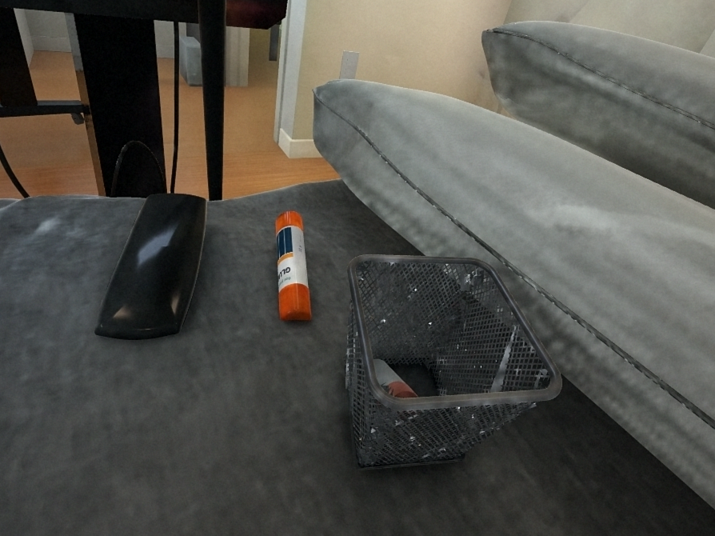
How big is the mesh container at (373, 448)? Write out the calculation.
True size ≈ 12.8 cm
Edge pixels: (442, 256), (460, 460)
Size in pixels = √((460 − 442)² + (460 − 256)²) = 205 px
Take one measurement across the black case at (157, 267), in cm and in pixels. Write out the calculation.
True size ≈ 6.4 cm
Edge pixels: (119, 257), (197, 279)
Size in pixels = √((197 − 119)² + (279 − 257)²) = 81 px
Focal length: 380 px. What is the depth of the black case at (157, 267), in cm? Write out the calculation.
Distance from the camera = focal length × true size ÷ size in pixels = 380 × 6.4 ÷ 81 = 30.0 cm
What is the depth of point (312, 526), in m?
0.209
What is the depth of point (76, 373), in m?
0.248
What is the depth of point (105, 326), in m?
0.266
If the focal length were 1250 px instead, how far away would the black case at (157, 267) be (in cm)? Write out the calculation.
Distance from the camera = focal length × true size ÷ size in pixels = 1250 × 6.4 ÷ 81 = 98.8 cm
